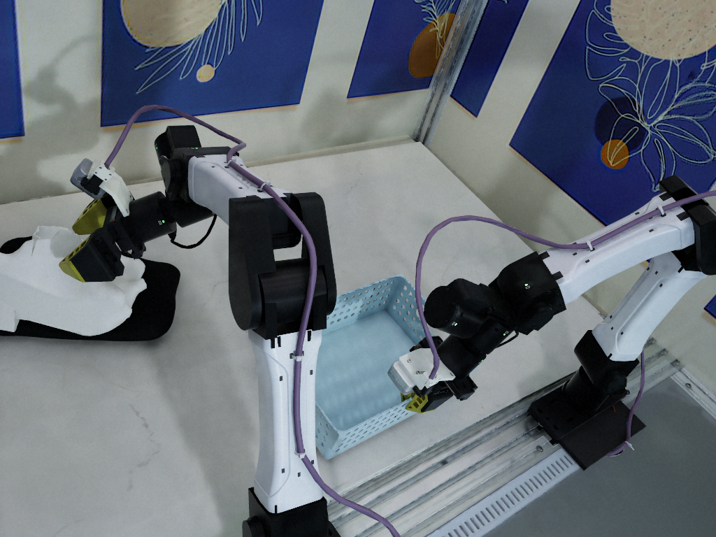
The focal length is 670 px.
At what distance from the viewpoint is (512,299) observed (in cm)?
87.5

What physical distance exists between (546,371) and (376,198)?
0.517 m

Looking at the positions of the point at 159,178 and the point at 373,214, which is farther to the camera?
the point at 373,214

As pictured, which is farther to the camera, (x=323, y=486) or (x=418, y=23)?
(x=418, y=23)

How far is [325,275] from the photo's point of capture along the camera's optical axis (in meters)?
0.658

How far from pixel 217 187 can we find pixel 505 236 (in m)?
0.896

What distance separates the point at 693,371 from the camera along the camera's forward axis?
51.72 inches

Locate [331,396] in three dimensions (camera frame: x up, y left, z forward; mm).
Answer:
(-198, 40, 1038)

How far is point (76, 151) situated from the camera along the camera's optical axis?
3.868ft

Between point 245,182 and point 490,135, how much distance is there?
39.10 inches

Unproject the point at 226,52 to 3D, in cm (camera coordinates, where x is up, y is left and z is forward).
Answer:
(39.3, 23.8, 122.3)

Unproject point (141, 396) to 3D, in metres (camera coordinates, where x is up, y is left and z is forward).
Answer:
(-0.181, 0.307, 0.957)

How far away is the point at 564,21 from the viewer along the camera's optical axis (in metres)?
1.354

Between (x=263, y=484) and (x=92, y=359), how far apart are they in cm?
40.8

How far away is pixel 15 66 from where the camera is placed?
3.333 ft

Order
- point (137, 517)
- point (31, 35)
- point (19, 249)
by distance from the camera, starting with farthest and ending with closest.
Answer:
1. point (31, 35)
2. point (19, 249)
3. point (137, 517)

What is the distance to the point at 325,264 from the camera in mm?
658

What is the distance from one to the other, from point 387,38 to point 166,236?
63.9 centimetres

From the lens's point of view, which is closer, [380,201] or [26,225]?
[26,225]

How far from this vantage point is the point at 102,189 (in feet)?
2.806

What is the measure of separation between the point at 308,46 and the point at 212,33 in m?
0.216

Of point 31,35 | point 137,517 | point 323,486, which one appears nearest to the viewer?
point 323,486

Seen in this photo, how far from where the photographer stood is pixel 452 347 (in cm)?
92.5
